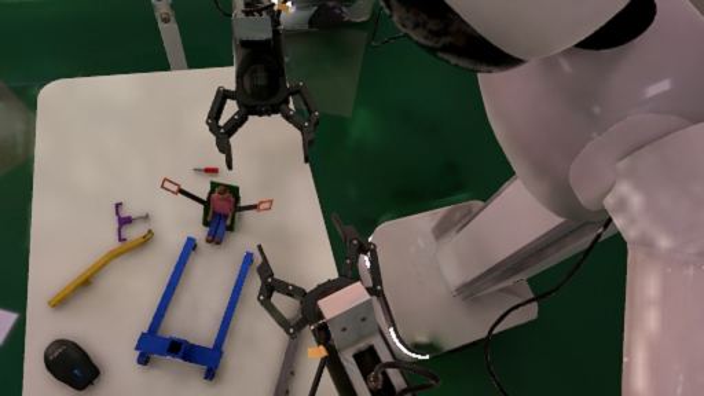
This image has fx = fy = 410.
> Measure how far the spreader located at x=145, y=215 and the grey forked bar located at x=292, y=344 are from each other.
41.9 cm
> So how long's the black computer mouse?
10.4 cm
> So how far away from us is the boom in this picture?
80.0 cm
